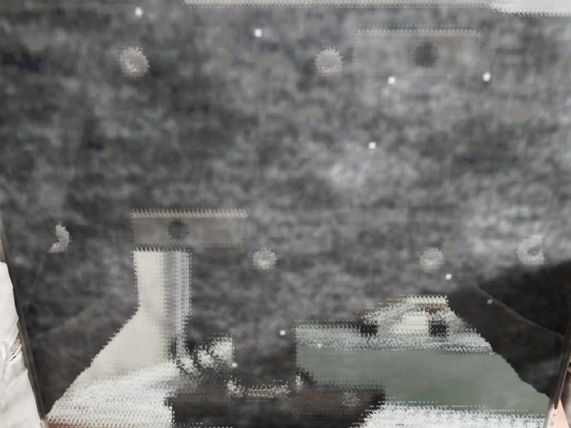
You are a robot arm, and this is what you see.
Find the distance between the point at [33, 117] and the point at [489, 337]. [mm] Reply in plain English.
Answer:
Best guess: 60 millimeters.
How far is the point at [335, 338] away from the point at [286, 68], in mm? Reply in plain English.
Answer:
34 millimeters or so.
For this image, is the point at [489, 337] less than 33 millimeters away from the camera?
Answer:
no
